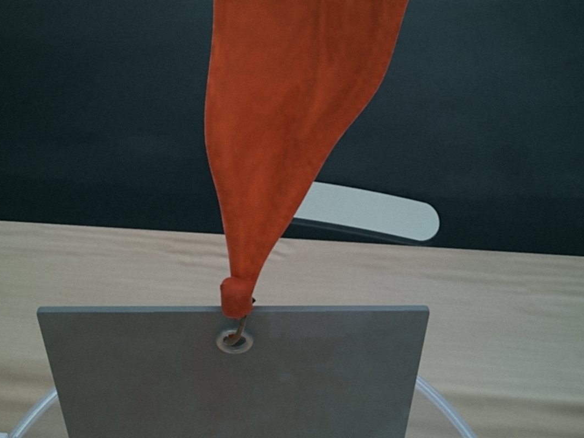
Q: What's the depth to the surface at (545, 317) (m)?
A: 0.294
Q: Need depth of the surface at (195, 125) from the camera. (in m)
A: 0.432
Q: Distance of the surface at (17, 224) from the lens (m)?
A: 0.323
